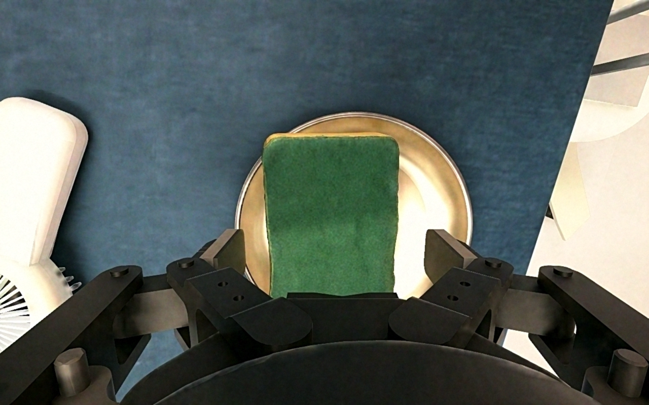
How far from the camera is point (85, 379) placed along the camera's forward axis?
64mm

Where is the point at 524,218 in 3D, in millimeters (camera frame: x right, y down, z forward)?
(126, 10, 199)

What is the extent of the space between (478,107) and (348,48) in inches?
3.24

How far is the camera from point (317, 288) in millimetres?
166

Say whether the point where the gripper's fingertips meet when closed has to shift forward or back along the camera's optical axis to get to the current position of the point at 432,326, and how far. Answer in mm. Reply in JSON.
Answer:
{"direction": "back", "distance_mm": 97}

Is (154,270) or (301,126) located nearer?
(301,126)

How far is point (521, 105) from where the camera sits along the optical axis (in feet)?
0.603

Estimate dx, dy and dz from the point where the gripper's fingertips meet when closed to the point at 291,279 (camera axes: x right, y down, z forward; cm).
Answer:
(-2.2, 1.9, 0.6)

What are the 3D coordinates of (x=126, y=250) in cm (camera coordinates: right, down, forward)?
(-12.7, 3.1, 20.4)

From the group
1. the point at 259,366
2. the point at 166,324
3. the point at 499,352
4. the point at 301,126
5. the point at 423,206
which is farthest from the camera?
the point at 423,206

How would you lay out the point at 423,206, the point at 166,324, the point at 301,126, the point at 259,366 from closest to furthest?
the point at 259,366 < the point at 166,324 < the point at 301,126 < the point at 423,206

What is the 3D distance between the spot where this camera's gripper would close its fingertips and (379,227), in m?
0.026

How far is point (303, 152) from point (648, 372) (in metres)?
0.125

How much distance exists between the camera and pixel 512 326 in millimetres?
101

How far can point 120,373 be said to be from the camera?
0.280 ft

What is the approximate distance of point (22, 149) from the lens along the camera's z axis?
0.549ft

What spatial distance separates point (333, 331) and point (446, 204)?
14.2cm

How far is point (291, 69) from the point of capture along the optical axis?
0.179 metres

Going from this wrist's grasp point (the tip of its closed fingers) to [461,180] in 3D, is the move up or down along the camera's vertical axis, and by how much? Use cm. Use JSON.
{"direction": "up", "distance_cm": 3.3}

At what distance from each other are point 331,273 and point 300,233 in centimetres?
2.8

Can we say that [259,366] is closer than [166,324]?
Yes

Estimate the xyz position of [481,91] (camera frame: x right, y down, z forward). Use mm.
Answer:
(90, -64, 182)

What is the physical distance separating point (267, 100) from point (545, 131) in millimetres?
164

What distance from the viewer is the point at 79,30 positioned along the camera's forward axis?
0.573 feet

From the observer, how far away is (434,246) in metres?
0.137

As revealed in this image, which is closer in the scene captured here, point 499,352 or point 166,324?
point 499,352

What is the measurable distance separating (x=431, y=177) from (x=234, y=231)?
11.7 cm
